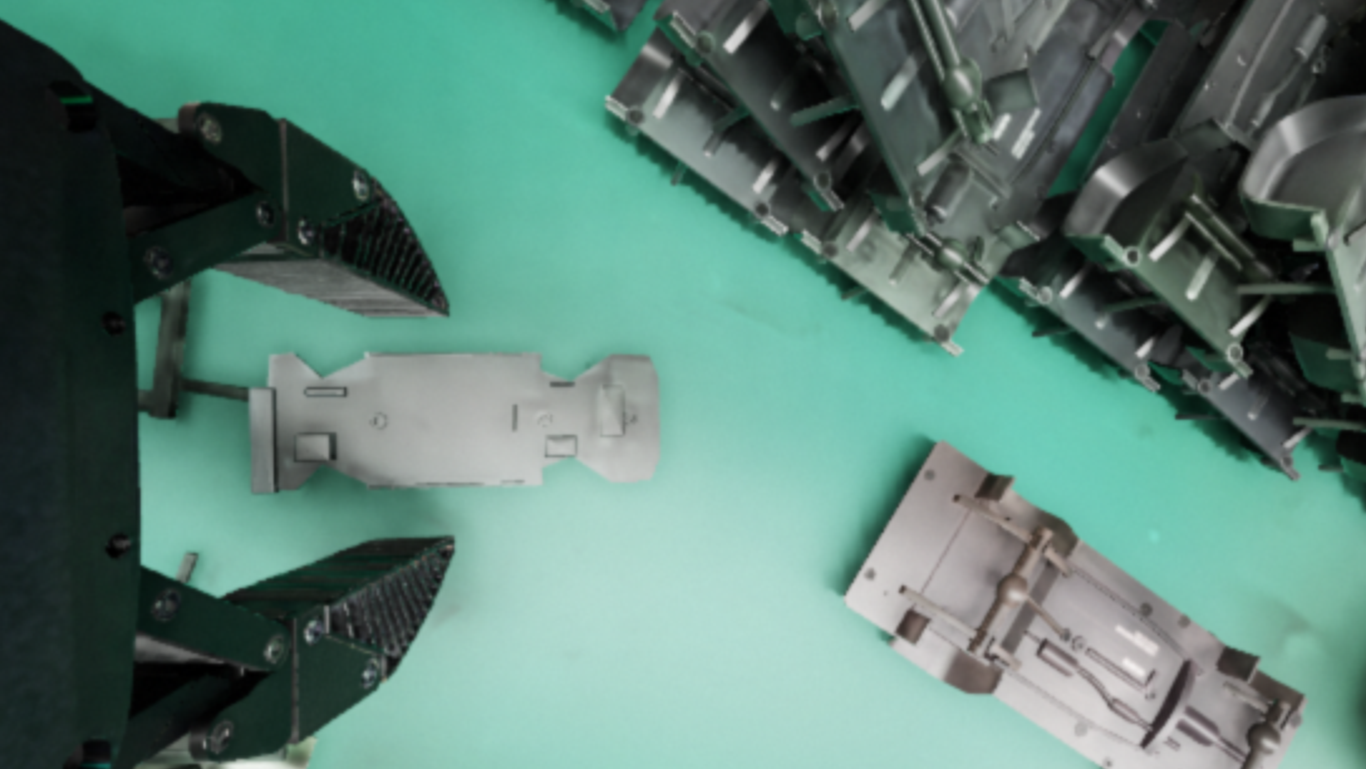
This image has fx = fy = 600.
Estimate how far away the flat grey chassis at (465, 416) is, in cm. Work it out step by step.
Real size ≈ 13.4 cm
Endpoints: (248, 424), (659, 410)
Size in the image = sqrt((659 - 248)^2 + (424 - 410)^2) = 411 px
Depth = focal length * real size / size in the image = 600 * 13.4 / 411 = 19.6 cm
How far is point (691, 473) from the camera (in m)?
0.225
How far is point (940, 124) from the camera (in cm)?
15.8
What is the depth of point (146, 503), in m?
0.192
